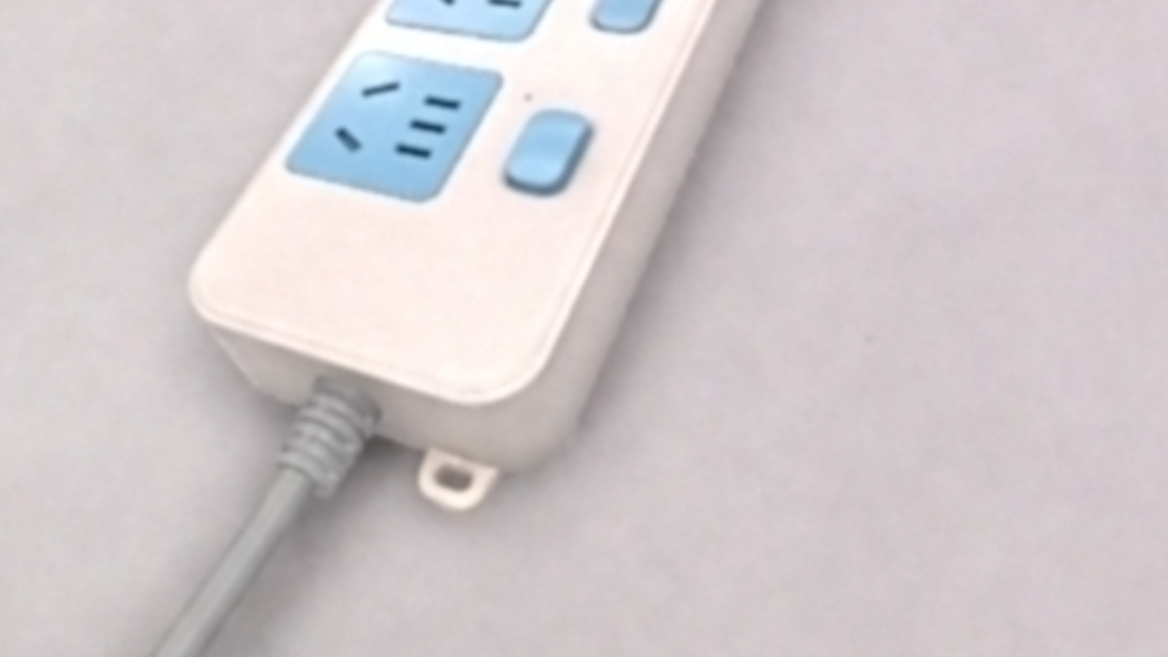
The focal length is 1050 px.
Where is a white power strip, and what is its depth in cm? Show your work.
Pixel: (518, 118)
Endpoints: (339, 54), (673, 200)
Size in the image = √((673 − 339)² + (200 − 54)²) = 365 px
Real size ≈ 7.5 cm
Distance from the camera = focal length × real size / size in the image = 1050 × 7.5 / 365 = 21.6 cm
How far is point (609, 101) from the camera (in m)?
0.194
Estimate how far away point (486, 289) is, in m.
0.174
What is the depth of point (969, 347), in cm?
18.0
